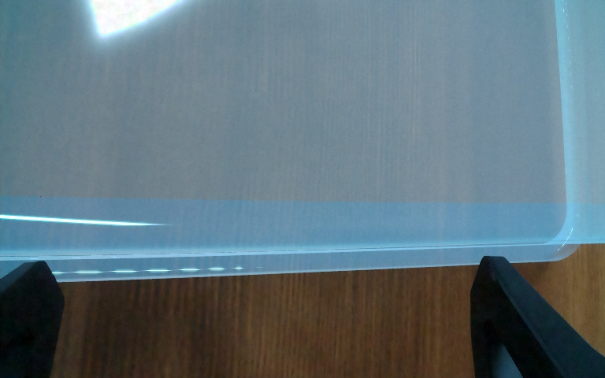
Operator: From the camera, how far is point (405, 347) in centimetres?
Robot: 20.4
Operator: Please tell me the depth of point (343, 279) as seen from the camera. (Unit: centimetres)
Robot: 19.6
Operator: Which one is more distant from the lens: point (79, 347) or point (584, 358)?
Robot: point (79, 347)
